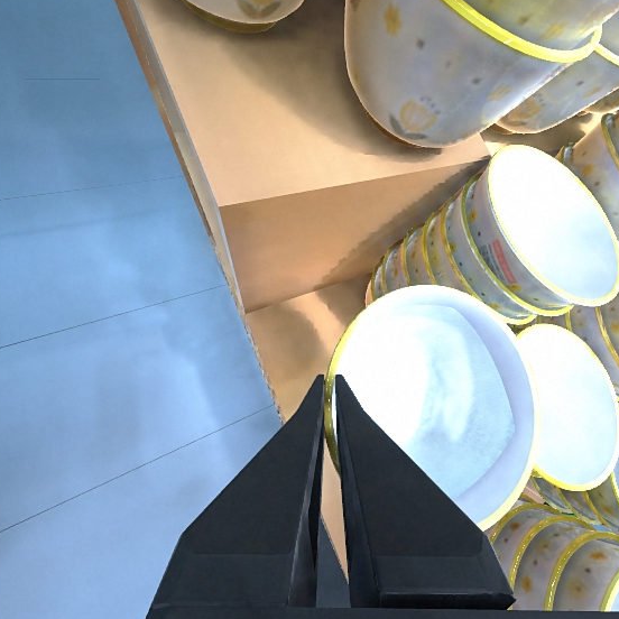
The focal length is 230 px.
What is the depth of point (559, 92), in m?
0.15
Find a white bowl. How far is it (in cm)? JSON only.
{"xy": [532, 232], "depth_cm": 20.4}
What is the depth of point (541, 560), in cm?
15.7
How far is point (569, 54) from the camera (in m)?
0.09
